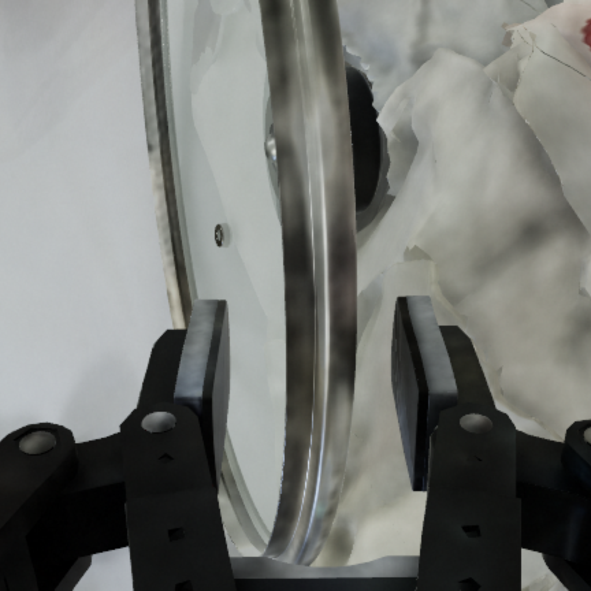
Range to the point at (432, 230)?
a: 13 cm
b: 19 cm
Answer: b
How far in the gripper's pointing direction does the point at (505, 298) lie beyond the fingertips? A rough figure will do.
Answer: 1 cm
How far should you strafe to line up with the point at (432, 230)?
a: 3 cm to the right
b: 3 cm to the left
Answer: a
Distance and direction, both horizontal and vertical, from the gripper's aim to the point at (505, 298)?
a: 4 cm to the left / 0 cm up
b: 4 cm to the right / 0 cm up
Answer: b
